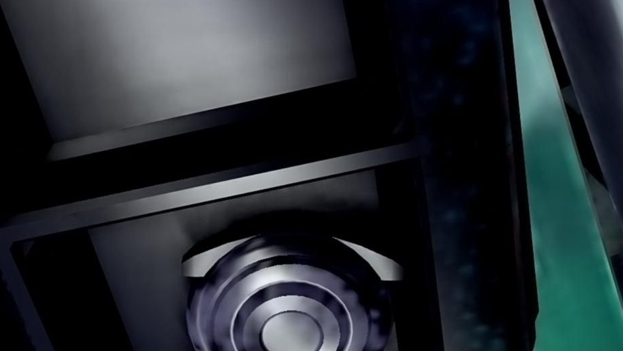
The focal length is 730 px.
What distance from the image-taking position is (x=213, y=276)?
5.22 inches

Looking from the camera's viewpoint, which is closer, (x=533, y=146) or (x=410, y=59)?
(x=410, y=59)

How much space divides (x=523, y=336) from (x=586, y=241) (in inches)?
9.54

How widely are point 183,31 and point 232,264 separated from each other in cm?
4.2

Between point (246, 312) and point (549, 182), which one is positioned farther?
point (549, 182)

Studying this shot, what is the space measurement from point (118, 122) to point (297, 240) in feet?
0.125

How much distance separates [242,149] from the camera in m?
0.121

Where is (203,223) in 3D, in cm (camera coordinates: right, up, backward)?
(-2.0, -0.9, -13.9)

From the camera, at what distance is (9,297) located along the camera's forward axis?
14.3 cm

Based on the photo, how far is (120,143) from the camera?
129 millimetres

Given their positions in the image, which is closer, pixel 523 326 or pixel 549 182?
pixel 523 326

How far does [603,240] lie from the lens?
1.168 ft

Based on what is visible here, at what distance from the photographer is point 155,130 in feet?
0.424

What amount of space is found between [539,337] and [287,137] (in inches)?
11.73

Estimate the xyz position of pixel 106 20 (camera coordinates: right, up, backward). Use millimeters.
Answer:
(-34, 26, -122)

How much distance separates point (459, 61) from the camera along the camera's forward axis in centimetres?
11.0

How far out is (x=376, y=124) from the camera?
0.119 m

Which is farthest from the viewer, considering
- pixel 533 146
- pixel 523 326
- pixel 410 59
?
pixel 533 146

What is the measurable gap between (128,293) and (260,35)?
0.058 metres

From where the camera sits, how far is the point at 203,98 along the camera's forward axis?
12.8 cm

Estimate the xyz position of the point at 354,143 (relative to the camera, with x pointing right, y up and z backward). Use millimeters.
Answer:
(7, 5, -116)

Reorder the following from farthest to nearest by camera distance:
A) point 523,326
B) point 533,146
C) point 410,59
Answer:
1. point 533,146
2. point 523,326
3. point 410,59

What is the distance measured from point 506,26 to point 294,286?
0.192ft
